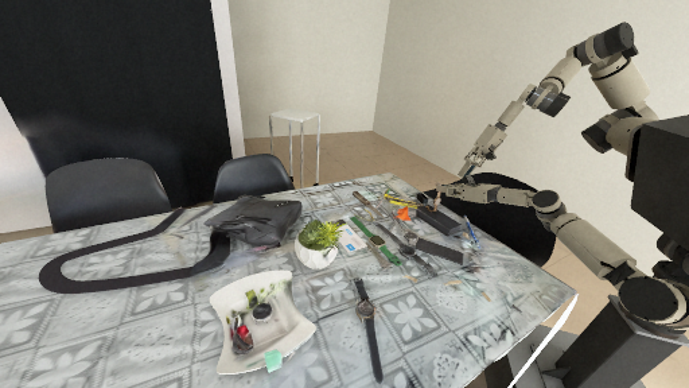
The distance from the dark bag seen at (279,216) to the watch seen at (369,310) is 0.384 m.
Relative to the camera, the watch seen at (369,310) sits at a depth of 0.603 m.
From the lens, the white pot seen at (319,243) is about 0.663 m away.
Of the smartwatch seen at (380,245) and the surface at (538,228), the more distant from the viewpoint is the surface at (538,228).
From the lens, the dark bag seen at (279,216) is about 0.797 m away.
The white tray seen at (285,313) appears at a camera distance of 0.589 m.
